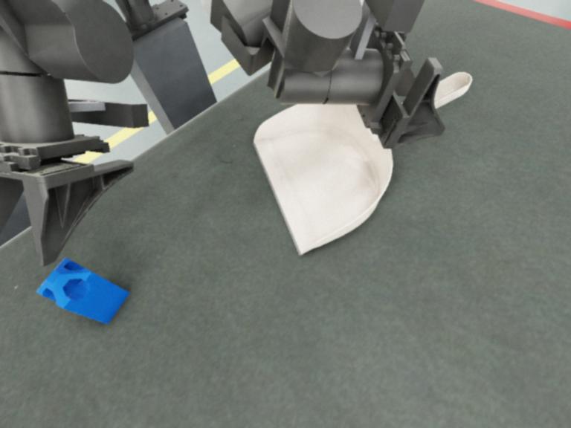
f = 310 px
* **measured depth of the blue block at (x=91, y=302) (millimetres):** 362
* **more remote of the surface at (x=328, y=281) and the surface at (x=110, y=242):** surface at (x=110, y=242)
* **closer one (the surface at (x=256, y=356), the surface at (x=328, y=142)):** surface at (x=256, y=356)
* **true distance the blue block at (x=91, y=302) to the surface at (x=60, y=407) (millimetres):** 119
